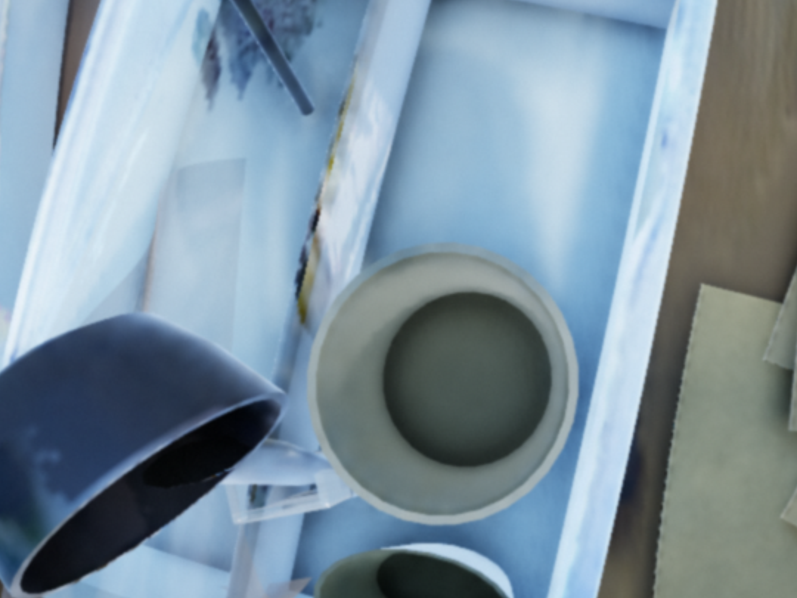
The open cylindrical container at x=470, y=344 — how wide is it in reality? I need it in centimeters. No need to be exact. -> Maybe 5 centimeters.
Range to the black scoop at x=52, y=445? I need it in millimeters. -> About 96 millimeters from the camera.
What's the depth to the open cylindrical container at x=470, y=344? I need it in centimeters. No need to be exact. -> 24 centimeters.
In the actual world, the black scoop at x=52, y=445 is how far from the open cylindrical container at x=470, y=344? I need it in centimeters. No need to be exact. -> Around 15 centimeters, point to point.
